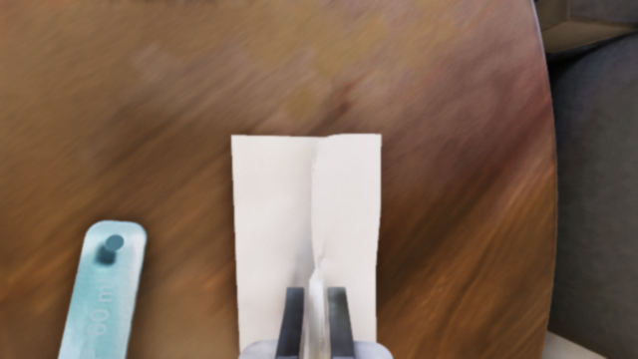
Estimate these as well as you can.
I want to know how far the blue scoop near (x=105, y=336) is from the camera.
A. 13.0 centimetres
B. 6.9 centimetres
A
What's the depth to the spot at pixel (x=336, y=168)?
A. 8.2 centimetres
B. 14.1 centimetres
B
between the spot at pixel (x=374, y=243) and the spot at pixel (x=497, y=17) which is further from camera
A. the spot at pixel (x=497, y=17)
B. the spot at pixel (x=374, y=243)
A
